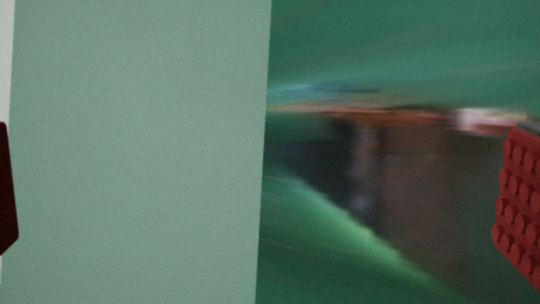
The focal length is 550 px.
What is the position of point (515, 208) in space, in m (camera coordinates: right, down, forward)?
(0.040, 0.009, 0.089)

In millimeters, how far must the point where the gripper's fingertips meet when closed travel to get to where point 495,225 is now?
45

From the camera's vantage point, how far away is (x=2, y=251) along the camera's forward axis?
0.299 feet

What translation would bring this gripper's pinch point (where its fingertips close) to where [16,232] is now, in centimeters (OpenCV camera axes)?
(-4.2, 1.2, -1.2)

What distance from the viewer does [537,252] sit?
0.273 feet

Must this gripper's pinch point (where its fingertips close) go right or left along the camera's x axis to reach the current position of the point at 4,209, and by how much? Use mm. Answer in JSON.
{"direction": "left", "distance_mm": 42}

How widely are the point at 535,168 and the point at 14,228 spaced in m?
0.09

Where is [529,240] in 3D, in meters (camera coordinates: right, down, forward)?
(0.039, 0.013, 0.083)

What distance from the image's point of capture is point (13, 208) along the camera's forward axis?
9.5 centimetres

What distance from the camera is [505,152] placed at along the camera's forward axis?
9.2cm

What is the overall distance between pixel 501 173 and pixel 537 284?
0.79 inches

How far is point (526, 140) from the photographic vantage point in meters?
0.09

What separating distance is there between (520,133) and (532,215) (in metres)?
0.01

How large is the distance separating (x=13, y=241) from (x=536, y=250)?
3.37 inches

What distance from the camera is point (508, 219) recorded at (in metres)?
0.09

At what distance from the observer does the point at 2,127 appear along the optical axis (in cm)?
9.1

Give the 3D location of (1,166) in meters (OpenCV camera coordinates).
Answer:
(-0.044, 0.002, 0.090)

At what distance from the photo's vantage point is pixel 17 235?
0.10 meters

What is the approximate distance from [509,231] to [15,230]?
0.09 meters

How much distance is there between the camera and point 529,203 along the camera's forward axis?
8.5 centimetres
